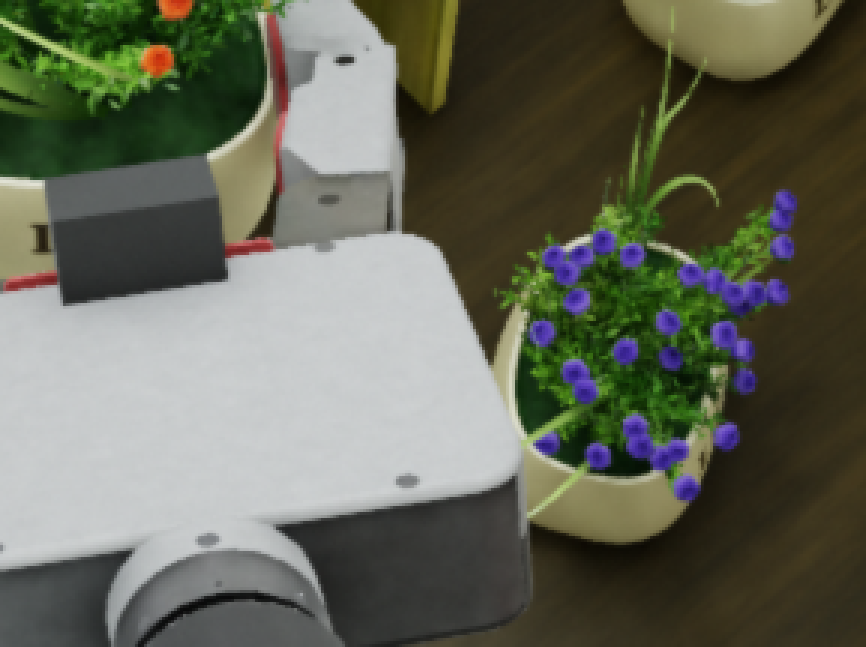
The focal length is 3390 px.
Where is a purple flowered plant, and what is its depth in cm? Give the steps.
Location: (621, 417)
Edge pixels: (548, 246), (754, 388)
Apparent size = √((754 - 548)² + (388 - 246)²) = 250 px
Physical size ≈ 9.3 cm
Distance = focal length · physical size / apparent size = 3390 · 9.3 / 250 = 126.1 cm
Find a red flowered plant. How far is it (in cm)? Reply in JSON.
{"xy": [52, 88], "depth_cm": 93.4}
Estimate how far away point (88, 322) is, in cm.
79.8
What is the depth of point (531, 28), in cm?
147.2
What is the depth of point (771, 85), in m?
1.46
